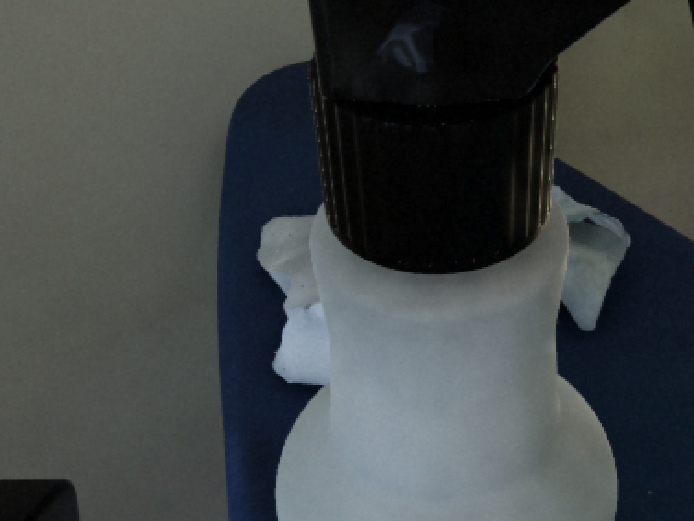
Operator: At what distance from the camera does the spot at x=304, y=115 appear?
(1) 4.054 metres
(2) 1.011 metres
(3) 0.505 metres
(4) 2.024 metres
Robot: 3
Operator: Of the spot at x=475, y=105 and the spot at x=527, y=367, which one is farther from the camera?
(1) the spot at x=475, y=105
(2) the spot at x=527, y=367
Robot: 2
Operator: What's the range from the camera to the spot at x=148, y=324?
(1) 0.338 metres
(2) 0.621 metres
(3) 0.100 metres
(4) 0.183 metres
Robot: 2
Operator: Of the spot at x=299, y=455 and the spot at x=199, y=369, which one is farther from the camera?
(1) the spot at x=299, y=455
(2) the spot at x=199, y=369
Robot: 2
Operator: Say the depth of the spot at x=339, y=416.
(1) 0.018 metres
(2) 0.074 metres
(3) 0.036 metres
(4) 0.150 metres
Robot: 4
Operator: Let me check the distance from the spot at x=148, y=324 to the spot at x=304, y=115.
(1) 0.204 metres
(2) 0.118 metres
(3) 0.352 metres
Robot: 1
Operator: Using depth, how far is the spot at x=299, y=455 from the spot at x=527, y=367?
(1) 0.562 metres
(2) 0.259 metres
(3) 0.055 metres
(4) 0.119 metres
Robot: 3
